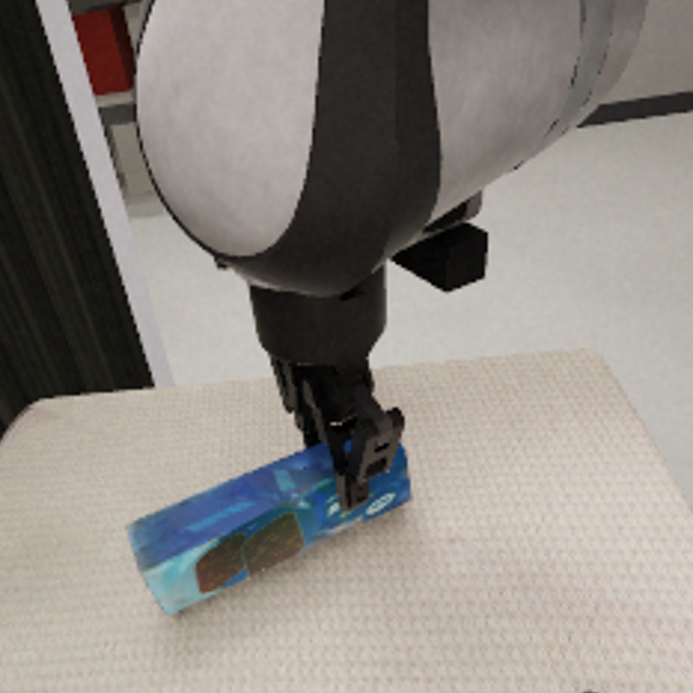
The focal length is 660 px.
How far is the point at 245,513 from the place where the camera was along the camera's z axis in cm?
40.4

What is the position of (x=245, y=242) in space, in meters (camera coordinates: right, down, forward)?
(-0.030, -0.027, 0.189)

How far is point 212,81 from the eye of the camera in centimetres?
17.0

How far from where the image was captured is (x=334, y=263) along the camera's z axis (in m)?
0.192

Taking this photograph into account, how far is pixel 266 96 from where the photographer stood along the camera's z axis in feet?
0.543

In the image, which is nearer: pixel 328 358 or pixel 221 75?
pixel 221 75

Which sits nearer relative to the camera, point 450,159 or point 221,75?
point 221,75

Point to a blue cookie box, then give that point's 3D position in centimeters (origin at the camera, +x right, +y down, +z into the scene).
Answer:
(176, 548), at (-10.8, 12.6, 38.3)

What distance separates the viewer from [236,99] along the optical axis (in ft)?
0.553

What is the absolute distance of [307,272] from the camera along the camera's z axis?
0.196 m

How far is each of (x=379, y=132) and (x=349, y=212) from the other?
20 mm

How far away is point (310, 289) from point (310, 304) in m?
0.129

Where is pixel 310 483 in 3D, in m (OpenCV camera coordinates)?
(-0.026, 0.091, 0.421)

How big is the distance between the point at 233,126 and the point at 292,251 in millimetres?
34

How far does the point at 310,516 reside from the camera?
426mm

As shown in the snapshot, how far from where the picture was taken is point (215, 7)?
16.5cm

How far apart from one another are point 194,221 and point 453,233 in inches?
7.80
